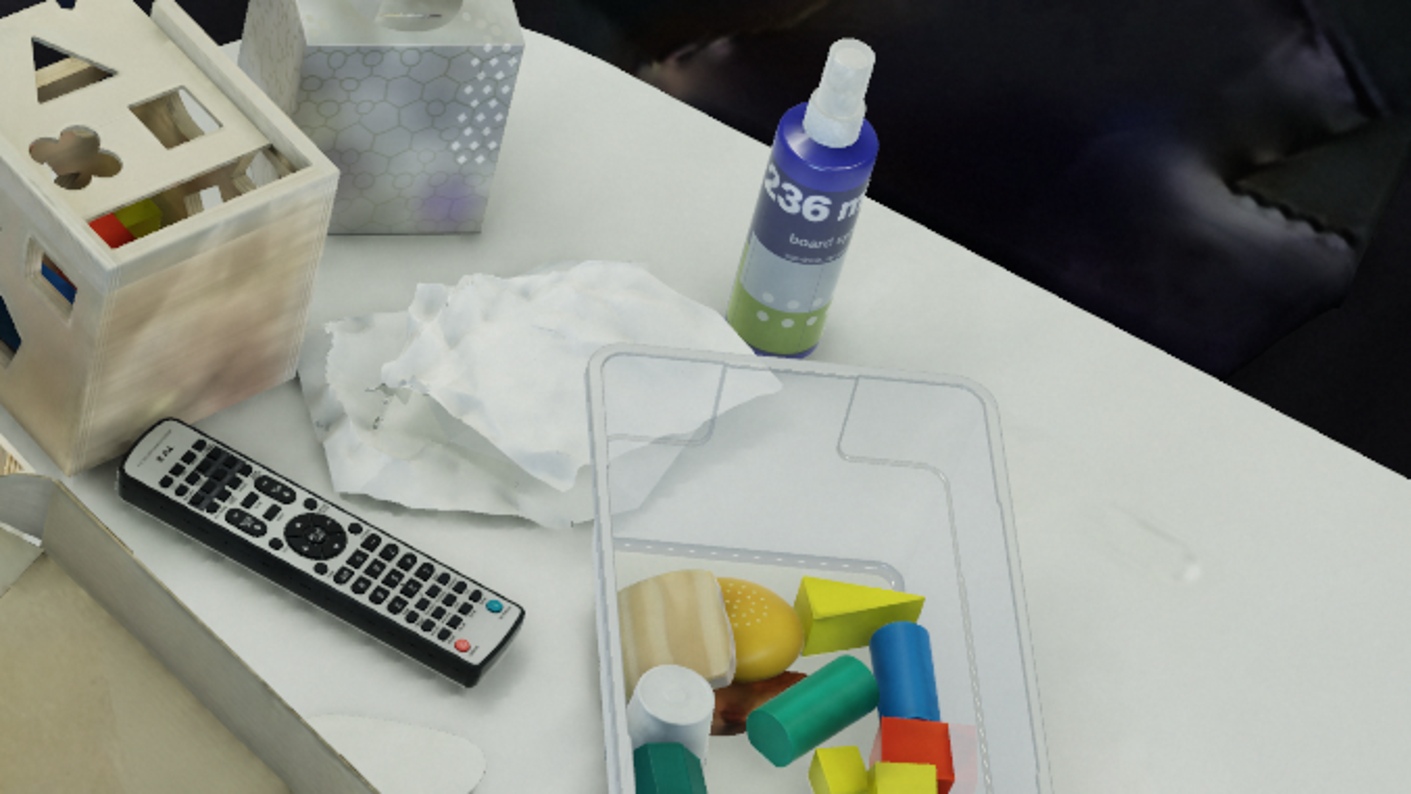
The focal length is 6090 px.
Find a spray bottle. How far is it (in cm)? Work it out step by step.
Location: (793, 265)
Opposite edges: (750, 219), (848, 248)
Apparent size = √((848 - 750)² + (248 - 219)²) = 102 px
Actual size ≈ 5.0 cm
Distance = focal length × actual size / apparent size = 6090 × 5.0 / 102 = 298.5 cm
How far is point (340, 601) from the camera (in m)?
2.866
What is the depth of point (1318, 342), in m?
4.246
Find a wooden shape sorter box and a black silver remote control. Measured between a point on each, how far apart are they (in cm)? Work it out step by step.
Wooden shape sorter box: pixel (211, 305), depth ≈ 290.2 cm
Black silver remote control: pixel (207, 467), depth ≈ 290.8 cm
Offset across the image ≈ 7.8 cm
Depth offset = 290.8 - 290.2 = 0.6 cm
Total distance = √(offset across the image² + depth offset²) = √(7.8² + 0.6²) = 7.8 cm
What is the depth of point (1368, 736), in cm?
293.4
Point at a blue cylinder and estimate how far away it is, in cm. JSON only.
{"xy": [890, 655], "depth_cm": 288.2}
